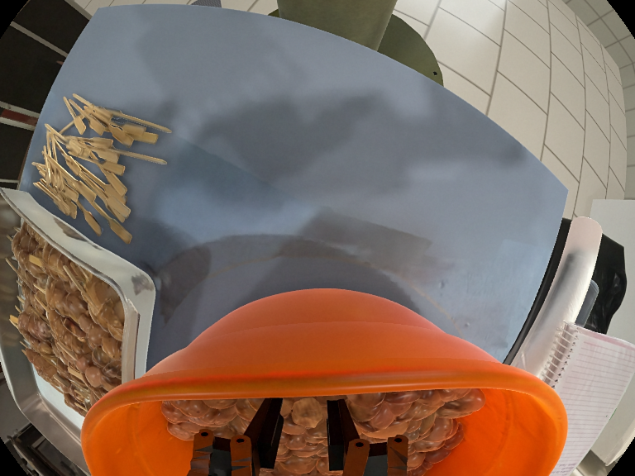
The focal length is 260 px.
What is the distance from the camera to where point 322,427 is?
16.6cm

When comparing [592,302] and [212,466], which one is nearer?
[212,466]

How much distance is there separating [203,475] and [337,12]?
0.371 meters

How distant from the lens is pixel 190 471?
68mm

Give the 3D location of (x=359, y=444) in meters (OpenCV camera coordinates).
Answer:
(0.021, 0.103, 0.099)

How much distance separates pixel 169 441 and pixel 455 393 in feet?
0.779

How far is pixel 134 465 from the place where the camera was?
0.103 metres

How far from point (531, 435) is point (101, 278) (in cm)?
31.1

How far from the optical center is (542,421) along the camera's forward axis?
0.250 ft

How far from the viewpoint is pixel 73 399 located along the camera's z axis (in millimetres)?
200

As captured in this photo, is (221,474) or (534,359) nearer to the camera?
(221,474)

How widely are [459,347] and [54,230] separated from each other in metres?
0.321

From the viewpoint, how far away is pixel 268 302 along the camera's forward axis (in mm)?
160

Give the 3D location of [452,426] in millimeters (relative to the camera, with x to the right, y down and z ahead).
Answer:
(113, 158, 154)

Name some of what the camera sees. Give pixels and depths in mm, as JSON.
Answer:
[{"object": "finished skewer", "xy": [81, 363], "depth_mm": 172}]

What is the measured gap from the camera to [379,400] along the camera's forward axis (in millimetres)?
134

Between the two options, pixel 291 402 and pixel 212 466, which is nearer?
pixel 212 466

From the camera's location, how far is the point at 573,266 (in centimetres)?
19.6
